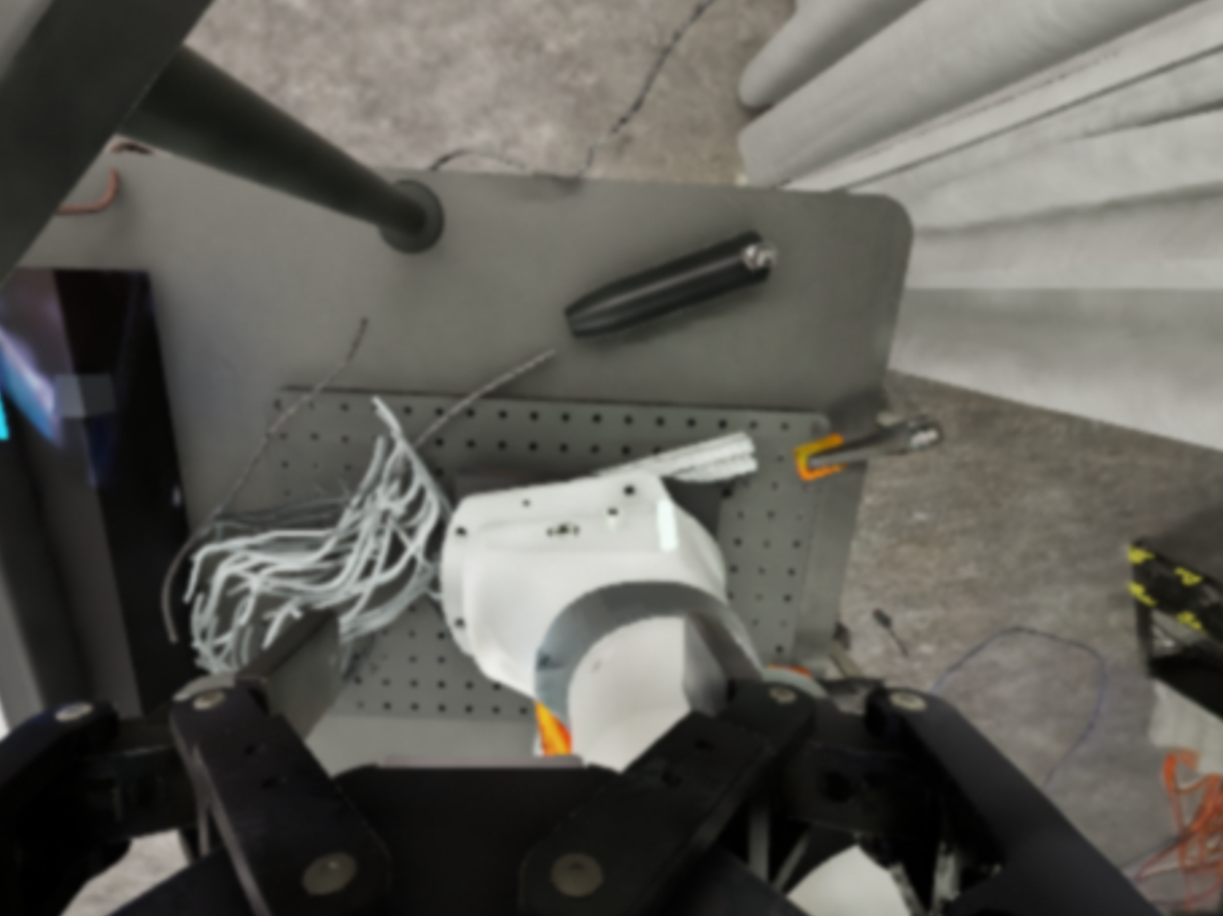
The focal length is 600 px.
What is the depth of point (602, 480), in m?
0.444
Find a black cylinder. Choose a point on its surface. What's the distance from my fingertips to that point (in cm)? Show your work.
Where the fingertips would meet: at (517, 627), depth ≈ 16.3 cm
Black cylinder: at (645, 300), depth ≈ 43.1 cm
Ahead = object depth − fingertip depth = 43.1 − 16.3 = 26.8 cm
Right of the fingertips ≈ 7.5 cm
Down from the fingertips ≈ -15.6 cm
Distance = √(ahead² + right² + down²) = √(26.8² + 7.5² + (-15.6)²) = 31.9 cm
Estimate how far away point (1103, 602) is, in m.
1.481
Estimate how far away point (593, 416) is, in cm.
47.8
